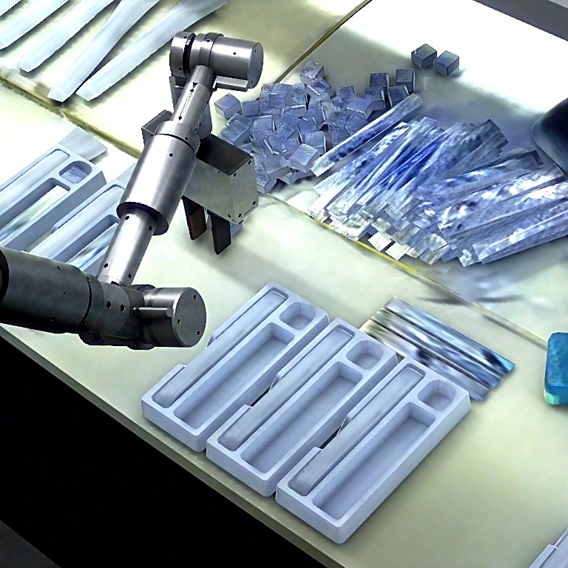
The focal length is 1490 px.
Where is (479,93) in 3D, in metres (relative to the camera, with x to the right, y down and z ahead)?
(0.269, -0.262, 2.048)

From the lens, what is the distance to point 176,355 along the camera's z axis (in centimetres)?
181.7

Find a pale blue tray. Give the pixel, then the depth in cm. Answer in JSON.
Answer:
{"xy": [293, 432], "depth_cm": 172.2}

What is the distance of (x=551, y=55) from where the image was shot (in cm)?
209.4

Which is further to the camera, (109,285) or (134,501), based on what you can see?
(134,501)

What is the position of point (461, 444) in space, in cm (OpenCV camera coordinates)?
(20.2, 18.3, 169.7)

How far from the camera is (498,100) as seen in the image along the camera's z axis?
2034 mm

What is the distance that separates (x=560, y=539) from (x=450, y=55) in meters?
0.765

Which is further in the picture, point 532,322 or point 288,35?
point 288,35

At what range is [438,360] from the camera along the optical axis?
1776mm

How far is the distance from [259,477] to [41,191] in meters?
0.579

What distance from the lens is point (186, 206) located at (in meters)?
1.901

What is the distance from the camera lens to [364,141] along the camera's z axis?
6.527 ft

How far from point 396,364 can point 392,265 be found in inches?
6.76

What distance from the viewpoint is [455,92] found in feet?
6.739

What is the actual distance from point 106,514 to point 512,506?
108.4cm

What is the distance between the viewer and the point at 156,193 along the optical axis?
1.572 metres

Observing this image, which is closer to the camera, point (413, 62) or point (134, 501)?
point (413, 62)
